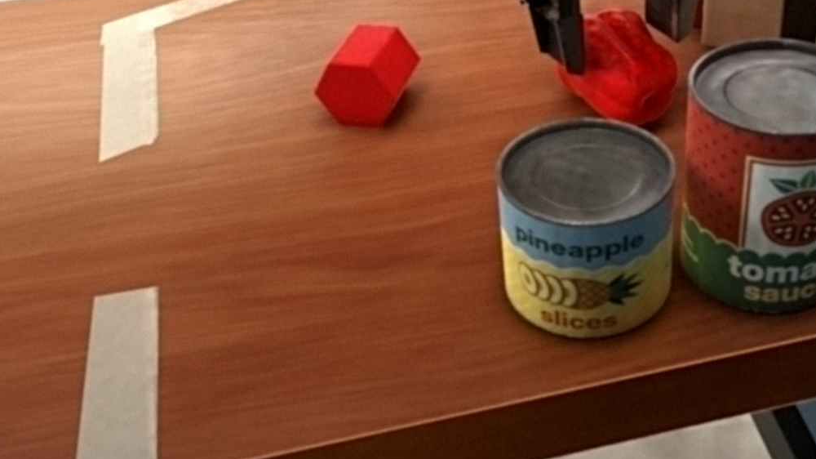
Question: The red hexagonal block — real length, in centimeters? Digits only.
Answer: 5.7

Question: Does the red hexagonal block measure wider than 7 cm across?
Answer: no

